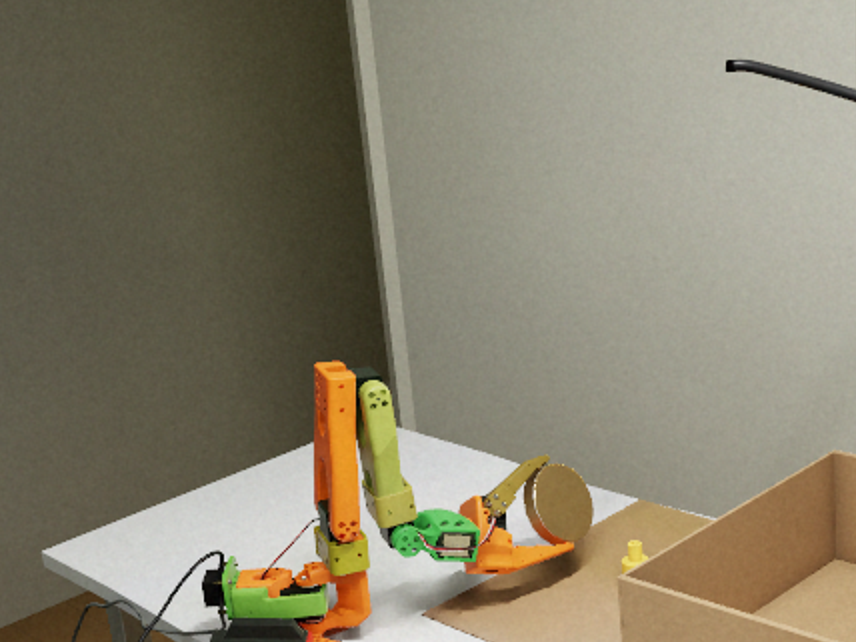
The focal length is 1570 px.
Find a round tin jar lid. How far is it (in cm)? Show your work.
Position in the image: (551, 519)
Edge pixels: (550, 464), (565, 541)
Size in the image = √((565 − 550)² + (541 − 464)²) = 78 px
Actual size ≈ 7.1 cm
Distance = focal length × actual size / size in the image = 1570 × 7.1 / 78 = 142.9 cm
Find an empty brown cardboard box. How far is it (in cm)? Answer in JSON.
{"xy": [795, 607], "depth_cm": 133.0}
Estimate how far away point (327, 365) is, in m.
1.317
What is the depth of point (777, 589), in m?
1.346
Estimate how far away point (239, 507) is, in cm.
169.5
